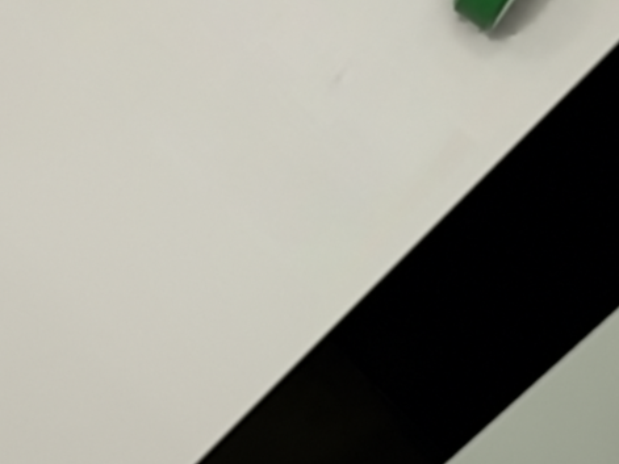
[INFO] pixel 497,440 vs pixel 392,439 nearer camera: pixel 497,440
[INFO] sensor-to-pixel 54,87 distance (meters): 1.56
[INFO] camera depth of pixel 117,113 (meters): 1.56
